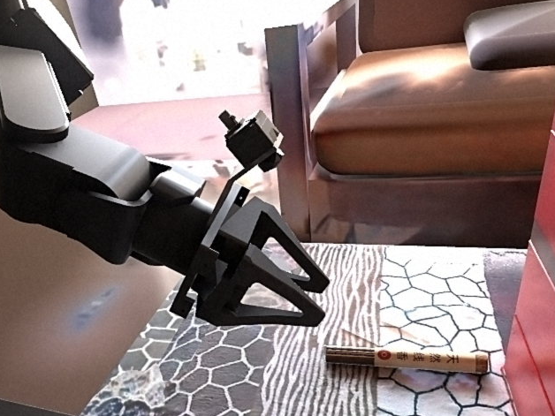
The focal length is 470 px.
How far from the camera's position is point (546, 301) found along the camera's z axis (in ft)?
0.92

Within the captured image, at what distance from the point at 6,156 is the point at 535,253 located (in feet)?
1.13

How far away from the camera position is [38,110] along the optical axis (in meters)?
0.33

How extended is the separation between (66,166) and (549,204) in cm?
29.2

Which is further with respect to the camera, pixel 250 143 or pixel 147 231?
pixel 147 231

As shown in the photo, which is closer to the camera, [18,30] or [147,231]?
[147,231]

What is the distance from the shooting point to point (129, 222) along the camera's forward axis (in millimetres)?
309

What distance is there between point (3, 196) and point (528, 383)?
0.38 meters

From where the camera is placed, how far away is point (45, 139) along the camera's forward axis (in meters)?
0.31

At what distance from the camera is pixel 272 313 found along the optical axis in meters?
0.34

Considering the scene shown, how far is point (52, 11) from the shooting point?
50.9cm

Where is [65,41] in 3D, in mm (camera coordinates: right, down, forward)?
(-199, -151, 444)

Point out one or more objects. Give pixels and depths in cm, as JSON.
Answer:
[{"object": "incense tube", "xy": [362, 356], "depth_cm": 37.3}]

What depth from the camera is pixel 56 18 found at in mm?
495

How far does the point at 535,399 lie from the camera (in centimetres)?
29.1

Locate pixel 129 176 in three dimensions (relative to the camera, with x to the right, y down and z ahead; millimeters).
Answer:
(-107, -20, 330)

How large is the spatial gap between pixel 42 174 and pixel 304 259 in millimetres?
196
